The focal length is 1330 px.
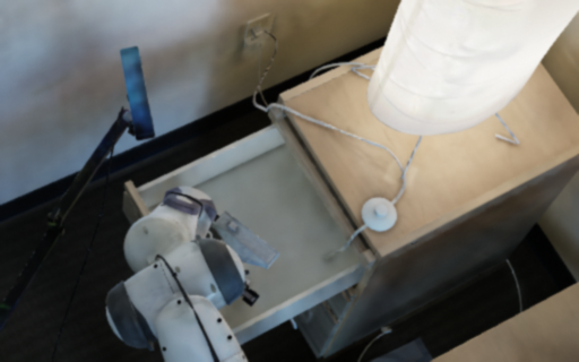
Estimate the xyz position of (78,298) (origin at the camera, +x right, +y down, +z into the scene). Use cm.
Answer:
(-50.8, 28.2, 320.9)

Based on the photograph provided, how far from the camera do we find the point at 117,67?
9.444 feet

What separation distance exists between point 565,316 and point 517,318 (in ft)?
0.315

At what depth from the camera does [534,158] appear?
2702mm

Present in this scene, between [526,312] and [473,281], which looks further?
[473,281]

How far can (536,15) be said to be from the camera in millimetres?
2225

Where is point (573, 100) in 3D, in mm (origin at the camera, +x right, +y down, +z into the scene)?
(634, -180, 2970)

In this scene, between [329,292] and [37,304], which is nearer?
[329,292]

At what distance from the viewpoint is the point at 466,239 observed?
9.336 ft

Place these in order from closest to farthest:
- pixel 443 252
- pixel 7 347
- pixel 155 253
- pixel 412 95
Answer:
pixel 155 253, pixel 412 95, pixel 443 252, pixel 7 347

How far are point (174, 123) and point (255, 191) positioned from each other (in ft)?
1.897

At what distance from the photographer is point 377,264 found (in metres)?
2.599

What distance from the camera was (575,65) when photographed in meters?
2.907

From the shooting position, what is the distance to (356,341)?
326.1 cm

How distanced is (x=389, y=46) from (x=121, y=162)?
3.613 ft

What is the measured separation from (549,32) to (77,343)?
4.673 feet

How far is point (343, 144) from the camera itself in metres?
2.656
